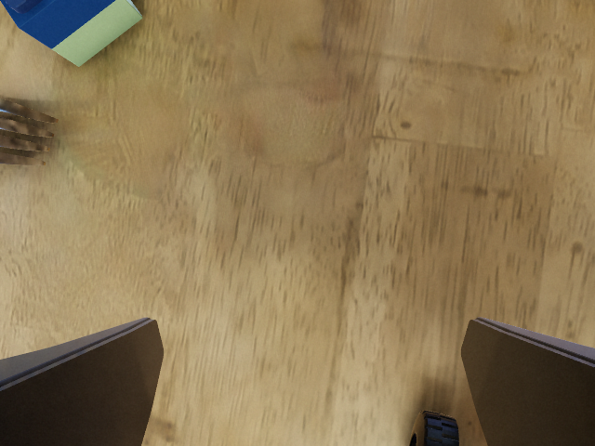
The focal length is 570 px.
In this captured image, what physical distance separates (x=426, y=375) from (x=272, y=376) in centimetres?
5.4

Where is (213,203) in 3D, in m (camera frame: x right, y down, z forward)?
(-0.031, -0.007, 0.213)

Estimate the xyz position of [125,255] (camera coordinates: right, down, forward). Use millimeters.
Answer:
(-65, 12, 216)

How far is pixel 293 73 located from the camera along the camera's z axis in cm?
21.2

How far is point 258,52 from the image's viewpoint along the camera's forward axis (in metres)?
0.214

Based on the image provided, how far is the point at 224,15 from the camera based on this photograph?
8.54 inches

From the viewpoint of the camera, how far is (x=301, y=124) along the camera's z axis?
0.691 feet

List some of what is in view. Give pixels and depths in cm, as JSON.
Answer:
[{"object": "fork", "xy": [9, 107], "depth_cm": 22.0}]

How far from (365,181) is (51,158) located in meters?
0.122

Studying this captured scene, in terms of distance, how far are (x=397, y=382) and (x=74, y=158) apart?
0.147m

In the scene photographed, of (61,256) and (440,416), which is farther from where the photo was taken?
(61,256)

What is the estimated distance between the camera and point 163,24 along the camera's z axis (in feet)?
0.722

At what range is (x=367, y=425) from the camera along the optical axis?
0.201 metres

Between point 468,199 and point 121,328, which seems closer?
point 121,328

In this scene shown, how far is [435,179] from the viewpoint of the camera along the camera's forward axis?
0.203m

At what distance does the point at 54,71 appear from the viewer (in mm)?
225

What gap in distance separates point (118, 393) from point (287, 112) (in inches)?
5.40

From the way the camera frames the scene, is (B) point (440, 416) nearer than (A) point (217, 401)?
Yes
